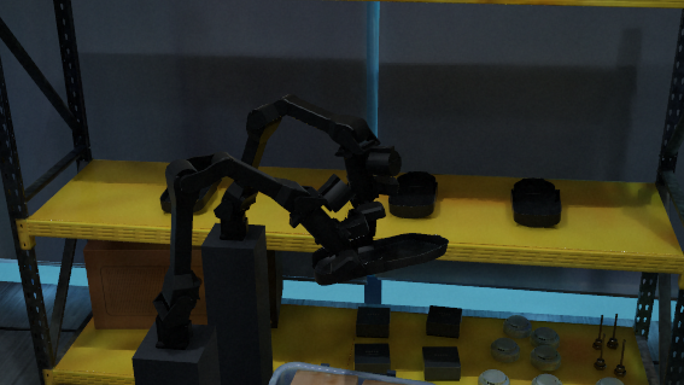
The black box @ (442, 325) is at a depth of 9.4 ft.
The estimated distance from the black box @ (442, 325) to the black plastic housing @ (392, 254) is 3.1 ft.
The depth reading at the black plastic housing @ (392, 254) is 6.6 ft.
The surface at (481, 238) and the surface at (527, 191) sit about 1.2 ft from each other.
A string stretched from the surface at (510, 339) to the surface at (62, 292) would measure 4.9 ft.
